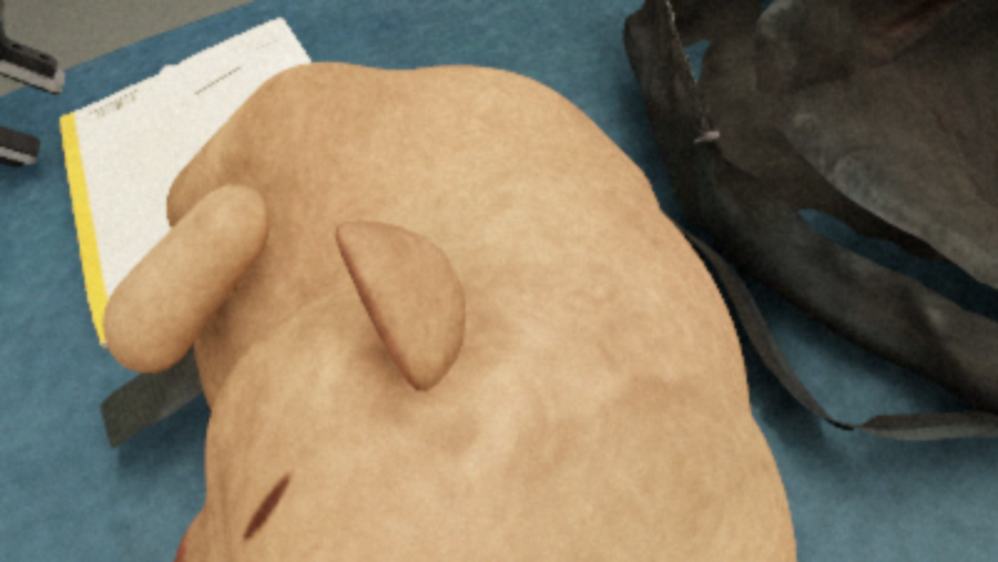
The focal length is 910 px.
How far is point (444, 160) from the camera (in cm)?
19.3
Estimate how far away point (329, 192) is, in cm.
19.3
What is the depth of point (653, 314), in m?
0.15
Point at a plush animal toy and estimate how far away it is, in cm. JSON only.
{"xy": [466, 351], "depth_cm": 12.7}
